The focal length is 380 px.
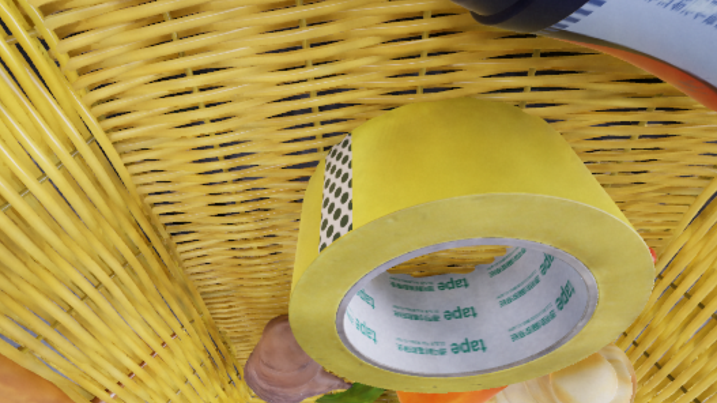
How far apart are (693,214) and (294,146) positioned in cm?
15.3

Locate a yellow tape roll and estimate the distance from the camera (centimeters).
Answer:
(562, 237), 9.5 centimeters

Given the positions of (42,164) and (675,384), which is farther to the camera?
(675,384)

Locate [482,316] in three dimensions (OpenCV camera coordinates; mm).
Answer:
(51, 47, 159)

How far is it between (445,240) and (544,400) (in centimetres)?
15.0

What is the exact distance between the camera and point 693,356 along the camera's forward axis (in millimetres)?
168

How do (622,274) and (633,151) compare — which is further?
(633,151)

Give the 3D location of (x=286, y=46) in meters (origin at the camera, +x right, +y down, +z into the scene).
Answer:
(-0.022, -0.045, 0.109)

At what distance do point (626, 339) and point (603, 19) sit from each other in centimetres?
18.8

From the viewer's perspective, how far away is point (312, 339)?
12.7cm

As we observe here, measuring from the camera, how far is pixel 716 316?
0.15 meters

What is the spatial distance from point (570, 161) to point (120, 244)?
0.503 ft

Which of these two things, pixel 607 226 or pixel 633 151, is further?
pixel 633 151

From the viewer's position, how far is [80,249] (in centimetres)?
12.8

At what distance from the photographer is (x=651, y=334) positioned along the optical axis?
0.18 metres

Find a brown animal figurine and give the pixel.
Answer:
(285, 379)

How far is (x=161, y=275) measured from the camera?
160mm

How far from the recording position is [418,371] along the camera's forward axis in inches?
5.74

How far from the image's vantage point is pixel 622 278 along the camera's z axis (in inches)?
4.20
